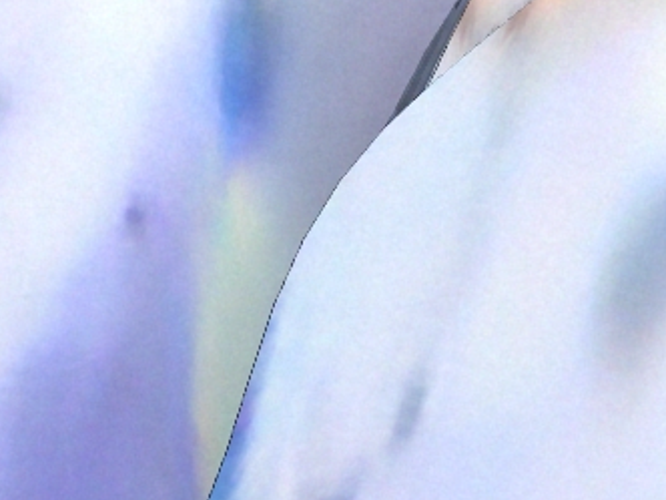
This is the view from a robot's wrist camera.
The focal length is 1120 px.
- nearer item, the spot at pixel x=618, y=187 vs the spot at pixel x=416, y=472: the spot at pixel x=416, y=472
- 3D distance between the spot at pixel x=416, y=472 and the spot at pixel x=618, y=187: 0.085 m
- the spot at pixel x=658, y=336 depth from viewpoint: 0.256 m
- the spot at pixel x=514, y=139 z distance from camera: 0.245 m
